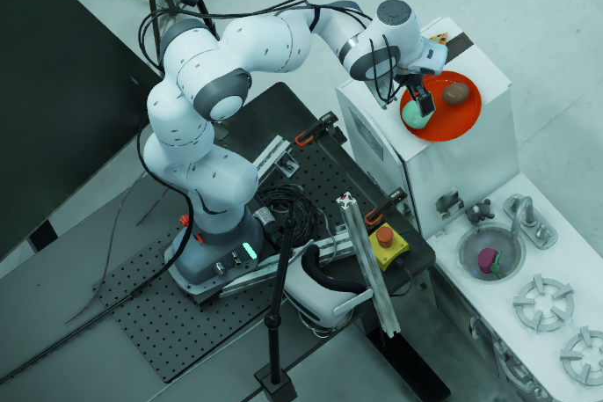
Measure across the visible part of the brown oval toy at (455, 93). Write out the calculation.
Physical size ≈ 5.9 cm
Edges: (442, 93), (469, 93)
Size in the image = 469 - 442 = 27 px
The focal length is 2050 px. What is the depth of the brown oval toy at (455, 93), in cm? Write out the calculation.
Depth = focal length × physical size / size in the image = 2050 × 5.9 / 27 = 448.0 cm
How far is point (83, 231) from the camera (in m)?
4.616
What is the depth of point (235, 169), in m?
4.131
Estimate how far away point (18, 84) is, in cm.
485.9
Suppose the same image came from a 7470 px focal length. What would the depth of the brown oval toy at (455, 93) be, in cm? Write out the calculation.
Depth = focal length × physical size / size in the image = 7470 × 5.9 / 27 = 1632.3 cm
